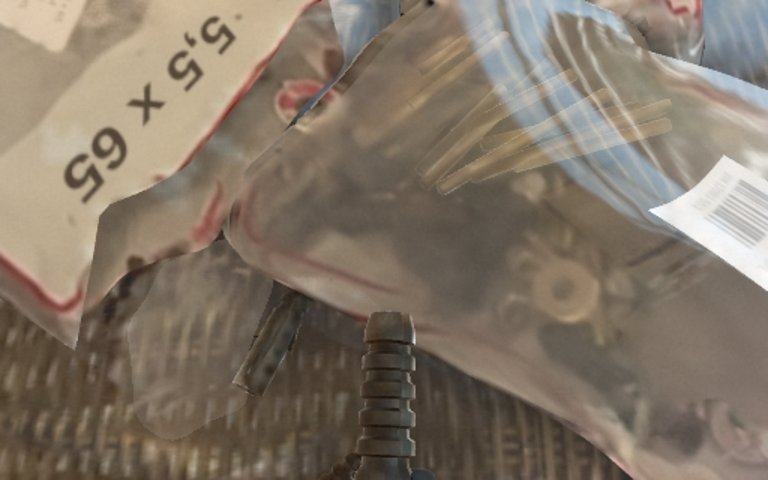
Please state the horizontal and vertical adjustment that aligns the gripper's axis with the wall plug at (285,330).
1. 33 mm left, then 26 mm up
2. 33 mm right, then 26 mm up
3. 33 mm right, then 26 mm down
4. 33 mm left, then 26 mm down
4.
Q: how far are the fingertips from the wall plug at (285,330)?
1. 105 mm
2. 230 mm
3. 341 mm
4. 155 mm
1.
